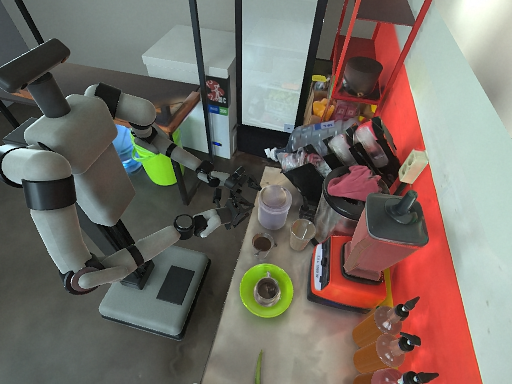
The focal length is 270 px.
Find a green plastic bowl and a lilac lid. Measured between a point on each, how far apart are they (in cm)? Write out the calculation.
Green plastic bowl: at (249, 275), depth ≈ 93.6 cm
Lilac lid: at (276, 202), depth ≈ 101.5 cm
Gap across the image ≈ 26.9 cm
Depth gap = 101.5 − 93.6 = 7.9 cm
Distance = √(gap across the image² + depth gap²) = √(26.9² + 7.9²) = 28.0 cm
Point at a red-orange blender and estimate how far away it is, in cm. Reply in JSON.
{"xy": [357, 296], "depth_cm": 81.9}
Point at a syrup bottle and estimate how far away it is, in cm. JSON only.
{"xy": [372, 327], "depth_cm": 73.6}
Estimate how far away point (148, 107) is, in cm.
83.1
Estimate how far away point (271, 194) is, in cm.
103.8
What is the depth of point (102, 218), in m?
0.89
